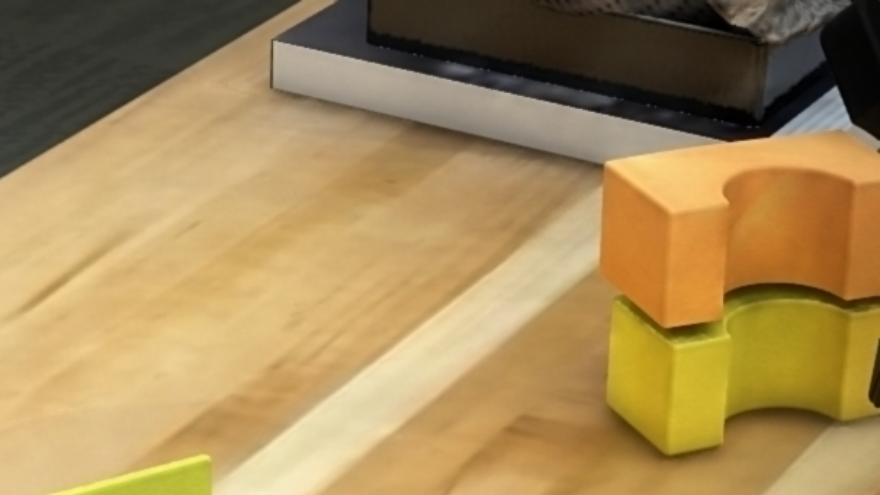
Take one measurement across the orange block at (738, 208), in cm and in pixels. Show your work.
Physical span ~ 4.1 cm
Edge pixels: (730, 142), (749, 284)
Span in pixels = sqrt((749 - 730)**2 + (284 - 142)**2) = 143 px
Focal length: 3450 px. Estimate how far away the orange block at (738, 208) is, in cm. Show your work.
Distance = focal length * physical span / span in pixels = 3450 * 4.1 / 143 = 98.9 cm
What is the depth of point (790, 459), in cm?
97.5
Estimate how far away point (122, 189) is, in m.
1.150
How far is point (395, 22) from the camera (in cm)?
120.4
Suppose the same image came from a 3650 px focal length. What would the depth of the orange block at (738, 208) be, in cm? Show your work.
Distance = focal length * physical span / span in pixels = 3650 * 4.1 / 143 = 104.7 cm
